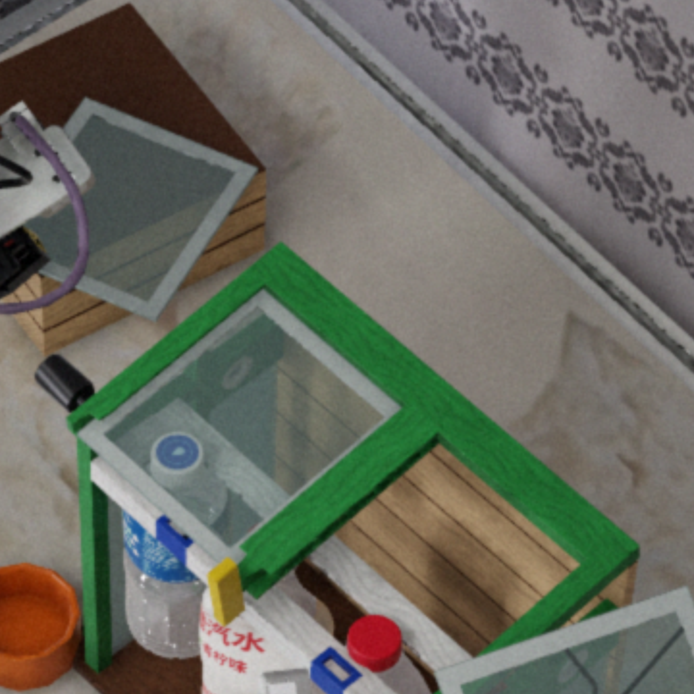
Operator: What's the camera depth reading for the spot at (x=76, y=344) (m)?
Robot: 2.69
Operator: What depth does the camera see the spot at (x=685, y=396) at (m)?
Robot: 2.68
Operator: distance from camera to the spot at (x=534, y=444) (m)?
Robot: 2.66
Operator: What's the depth to the spot at (x=612, y=241) (m)?
Robot: 2.76
Operator: How far would I have to move to get from the spot at (x=76, y=344) to the spot at (x=567, y=571) in a straight line (m)?
Robot: 0.49
